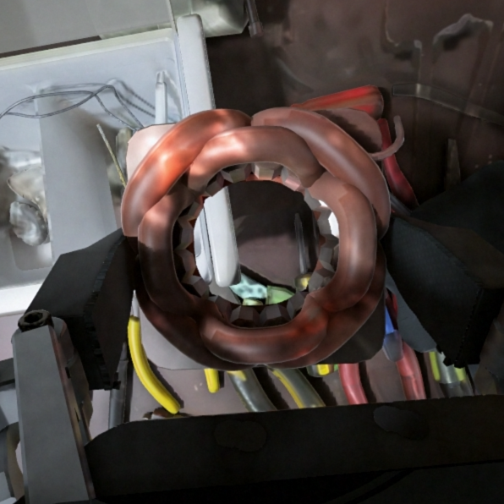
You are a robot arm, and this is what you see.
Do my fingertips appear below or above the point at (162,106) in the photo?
The fingertips appear below the point at (162,106) in the photo.
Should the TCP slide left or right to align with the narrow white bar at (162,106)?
Going by the photo, left.
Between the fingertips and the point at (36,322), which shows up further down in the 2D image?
The point at (36,322) is further down in the 2D image.
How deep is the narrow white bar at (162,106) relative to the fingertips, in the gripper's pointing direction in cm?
Still 12.7 cm.
